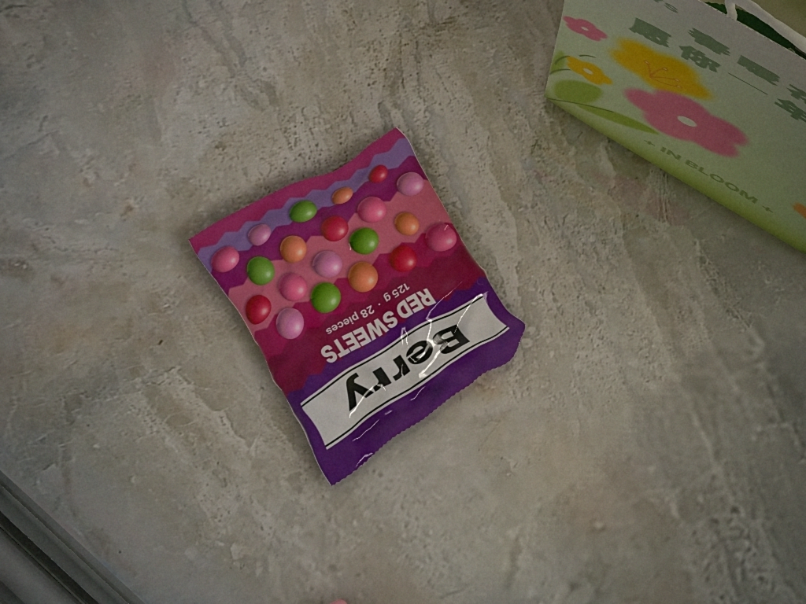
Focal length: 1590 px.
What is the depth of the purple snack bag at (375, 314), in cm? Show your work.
Physical span ~ 14.8 cm
Edge pixels: (298, 181), (432, 412)
Span in pixels = sqrt((432 - 298)**2 + (412 - 181)**2) = 267 px
Distance from the camera = focal length * physical span / span in pixels = 1590 * 14.8 / 267 = 88.1 cm
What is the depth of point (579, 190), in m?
0.901
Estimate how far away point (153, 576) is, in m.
0.871
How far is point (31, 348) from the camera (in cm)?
89.2
